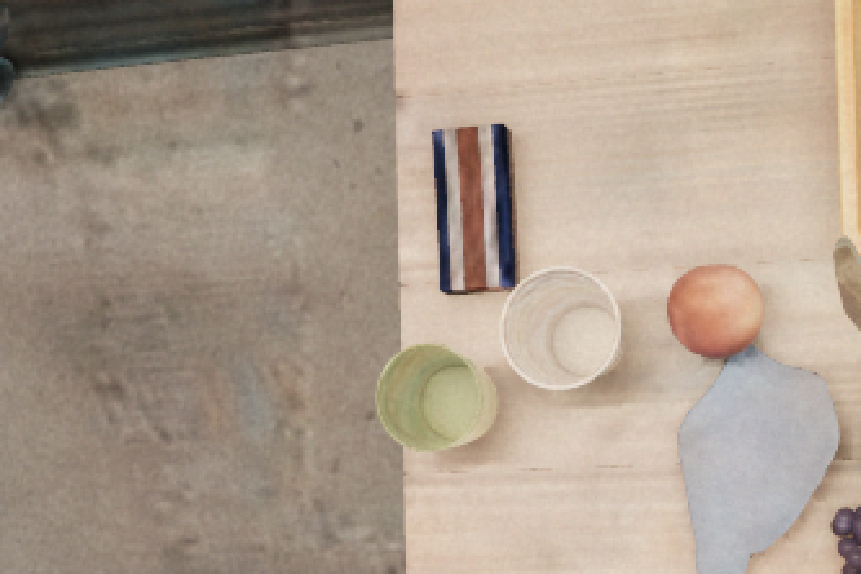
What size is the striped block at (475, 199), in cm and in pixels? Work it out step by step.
True size ~ 12.8 cm
Opposite edges: (471, 127), (480, 291)
Apparent size = sqrt((480 - 471)**2 + (291 - 127)**2) = 164 px
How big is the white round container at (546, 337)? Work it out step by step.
True size ~ 8.8 cm
Opposite edges: (545, 269), (574, 387)
Apparent size = sqrt((574 - 545)**2 + (387 - 269)**2) = 122 px
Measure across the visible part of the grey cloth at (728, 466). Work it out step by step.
True size ~ 10.9 cm
Opposite edges: (680, 429), (796, 518)
Apparent size = sqrt((796 - 680)**2 + (518 - 429)**2) = 146 px
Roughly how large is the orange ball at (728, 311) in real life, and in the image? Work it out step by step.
True size ~ 7.0 cm
Opposite edges: (667, 311), (764, 311)
Apparent size = 764 - 667 = 97 px
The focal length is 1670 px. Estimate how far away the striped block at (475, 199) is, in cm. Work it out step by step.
Depth = focal length * true size / apparent size = 1670 * 12.8 / 164 = 130.3 cm
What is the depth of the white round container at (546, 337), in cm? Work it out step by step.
Depth = focal length * true size / apparent size = 1670 * 8.8 / 122 = 120.5 cm
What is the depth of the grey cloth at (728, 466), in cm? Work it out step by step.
Depth = focal length * true size / apparent size = 1670 * 10.9 / 146 = 124.7 cm
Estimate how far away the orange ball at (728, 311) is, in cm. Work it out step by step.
Depth = focal length * true size / apparent size = 1670 * 7.0 / 97 = 120.5 cm
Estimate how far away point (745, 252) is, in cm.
126.1
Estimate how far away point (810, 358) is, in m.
1.245
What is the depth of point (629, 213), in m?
1.285
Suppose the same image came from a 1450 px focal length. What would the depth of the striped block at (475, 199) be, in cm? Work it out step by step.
Depth = focal length * true size / apparent size = 1450 * 12.8 / 164 = 113.2 cm
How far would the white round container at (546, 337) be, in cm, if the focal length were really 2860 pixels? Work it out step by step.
Depth = focal length * true size / apparent size = 2860 * 8.8 / 122 = 206.3 cm
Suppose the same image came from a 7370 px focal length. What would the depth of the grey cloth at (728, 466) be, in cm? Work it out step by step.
Depth = focal length * true size / apparent size = 7370 * 10.9 / 146 = 550.2 cm
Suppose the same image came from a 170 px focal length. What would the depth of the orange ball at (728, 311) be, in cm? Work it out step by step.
Depth = focal length * true size / apparent size = 170 * 7.0 / 97 = 12.3 cm
